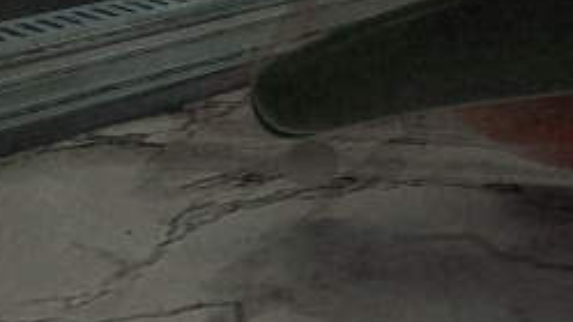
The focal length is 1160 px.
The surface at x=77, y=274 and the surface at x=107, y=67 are seven inches apart.
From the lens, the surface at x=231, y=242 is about thirteen inches away.
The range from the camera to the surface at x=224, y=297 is twelve inches.
